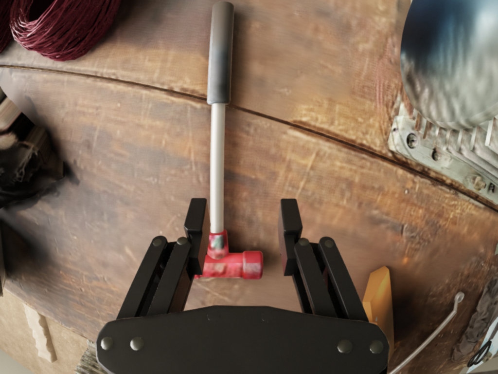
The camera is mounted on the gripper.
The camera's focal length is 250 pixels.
(1) how far r the fingers from the red mallet at <222, 21>
Solution: roughly 200 millimetres
(2) Relative to my gripper, is the spot at <376, 281> on the left or the right?
Solution: Looks like right.
(3) Are my fingertips within 130 millimetres of the spot at <56, 159>? (Y/N)
Solution: N.
(4) From the camera, how far is the spot at <468, 144>?
Solution: Somewhere near 146 millimetres.
(5) Would the spot at <376, 281> remain out ahead of the end effector after it moves 20 millimetres forward? (Y/N)
Solution: Y.
